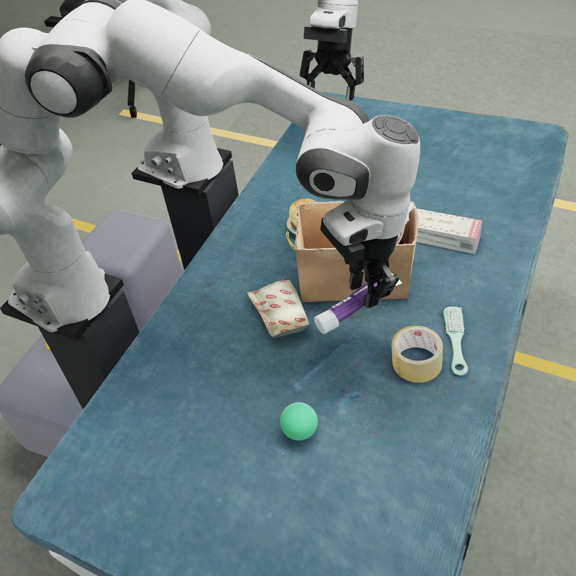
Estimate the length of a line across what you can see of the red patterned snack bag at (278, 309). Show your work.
Actual size ~ 8.5 cm
Edge pixels: (261, 316), (300, 301)
Apparent size = sqrt((300 - 261)**2 + (316 - 301)**2) = 42 px
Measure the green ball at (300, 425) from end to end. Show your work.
Actual size ~ 6.4 cm
Edge pixels: (290, 404), (307, 438)
Apparent size = sqrt((307 - 290)**2 + (438 - 404)**2) = 38 px
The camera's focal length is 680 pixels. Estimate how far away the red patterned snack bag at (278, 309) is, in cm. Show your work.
Depth = focal length * actual size / apparent size = 680 * 8.5 / 42 = 137.6 cm
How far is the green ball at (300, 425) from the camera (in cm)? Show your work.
Depth = focal length * actual size / apparent size = 680 * 6.4 / 38 = 114.5 cm
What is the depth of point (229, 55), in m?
0.962
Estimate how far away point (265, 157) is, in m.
3.079
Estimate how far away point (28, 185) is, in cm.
118.2
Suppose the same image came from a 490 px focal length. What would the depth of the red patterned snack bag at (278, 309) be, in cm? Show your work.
Depth = focal length * actual size / apparent size = 490 * 8.5 / 42 = 99.2 cm
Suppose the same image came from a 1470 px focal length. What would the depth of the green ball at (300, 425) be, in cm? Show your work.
Depth = focal length * actual size / apparent size = 1470 * 6.4 / 38 = 247.6 cm
